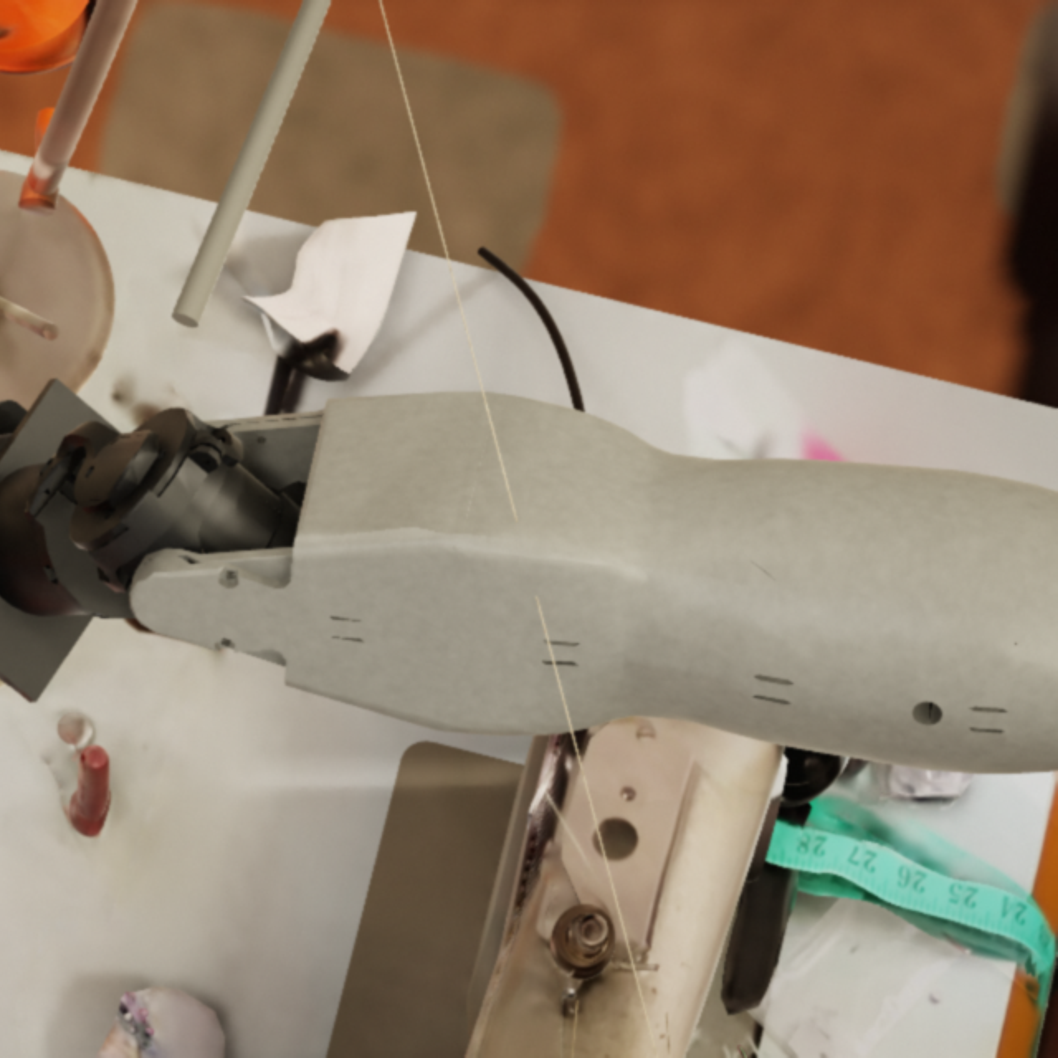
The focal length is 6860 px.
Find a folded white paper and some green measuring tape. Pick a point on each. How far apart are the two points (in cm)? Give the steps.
Folded white paper: at (311, 343), depth ≈ 292.3 cm
Green measuring tape: at (863, 875), depth ≈ 283.5 cm
Difference in the image plane ≈ 31.8 cm
Depth difference = 292.3 - 283.5 = 8.8 cm
Straight-line distance = sqrt(difference in the image plane^2 + depth difference^2) = sqrt(31.8^2 + 8.8^2) = 33.0 cm
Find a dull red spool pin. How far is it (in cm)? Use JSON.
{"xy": [86, 799], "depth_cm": 283.7}
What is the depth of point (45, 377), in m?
2.742
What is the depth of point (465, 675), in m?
2.406
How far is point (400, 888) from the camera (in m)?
2.865
